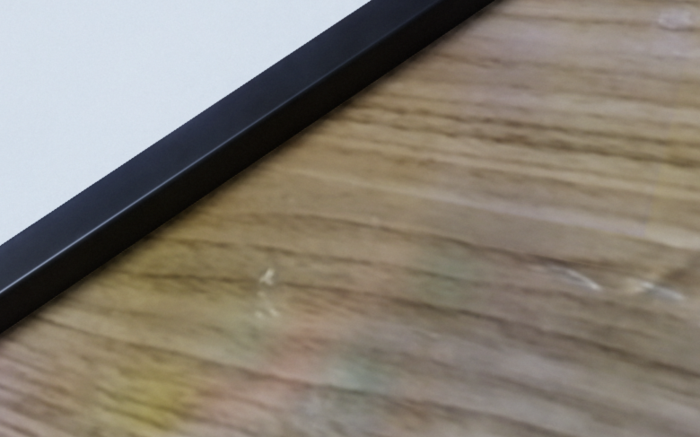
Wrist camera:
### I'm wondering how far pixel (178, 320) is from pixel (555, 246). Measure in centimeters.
About 8.4 cm.

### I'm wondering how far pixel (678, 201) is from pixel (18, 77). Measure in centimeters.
About 17.0 cm.

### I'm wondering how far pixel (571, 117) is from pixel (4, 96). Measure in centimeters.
About 14.6 cm.

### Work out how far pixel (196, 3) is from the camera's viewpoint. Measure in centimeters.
About 23.6 cm.

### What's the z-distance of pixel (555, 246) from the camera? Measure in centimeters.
About 18.3 cm.

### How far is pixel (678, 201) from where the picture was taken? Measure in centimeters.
About 18.1 cm.

